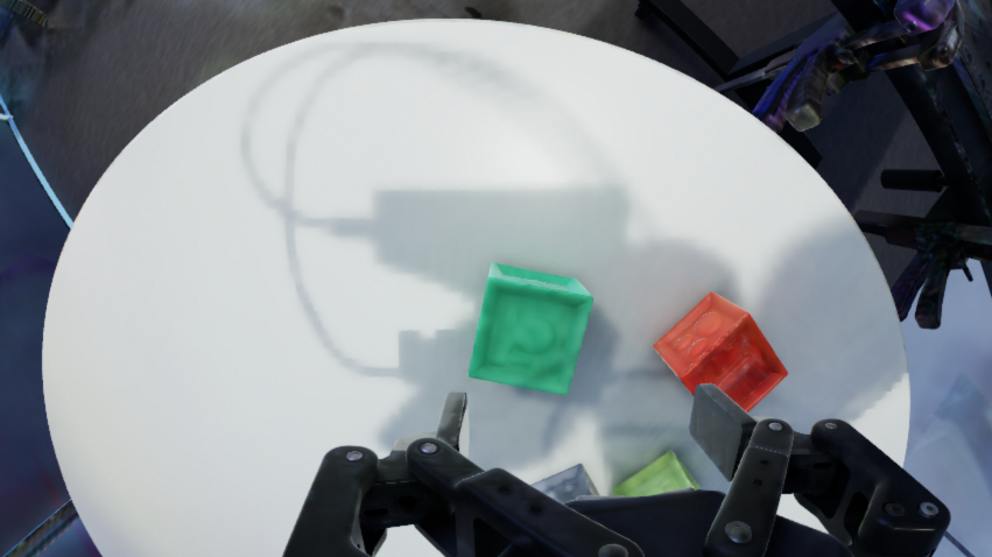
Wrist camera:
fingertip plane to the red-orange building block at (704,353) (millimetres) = 55
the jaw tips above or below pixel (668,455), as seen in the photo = above
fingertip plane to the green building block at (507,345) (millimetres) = 60
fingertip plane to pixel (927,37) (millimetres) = 22
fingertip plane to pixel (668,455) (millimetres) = 106
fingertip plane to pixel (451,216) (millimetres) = 109
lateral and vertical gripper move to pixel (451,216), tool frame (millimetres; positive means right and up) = -59, 66
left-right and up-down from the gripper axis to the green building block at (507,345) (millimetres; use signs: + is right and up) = -26, 2
